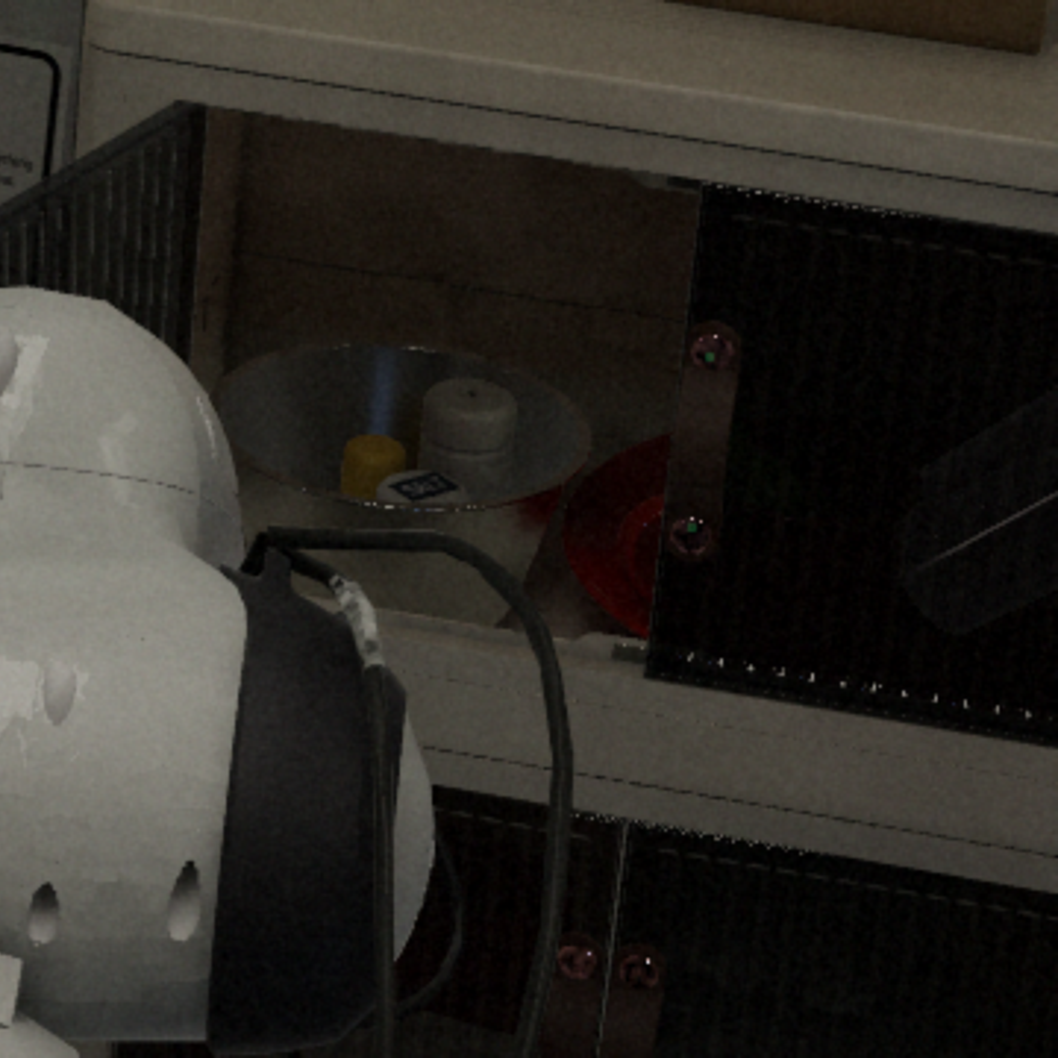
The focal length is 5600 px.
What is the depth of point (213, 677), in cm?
128.5
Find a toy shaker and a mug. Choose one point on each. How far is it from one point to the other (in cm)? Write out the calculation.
Toy shaker: pixel (454, 427), depth ≈ 220.2 cm
Mug: pixel (648, 515), depth ≈ 217.0 cm
Difference across the image ≈ 8.1 cm
Depth difference = 220.2 - 217.0 = 3.2 cm
Distance = √(difference across the image² + depth difference²) = √(8.1² + 3.2²) = 8.7 cm
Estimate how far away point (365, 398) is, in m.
2.281
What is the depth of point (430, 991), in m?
1.812
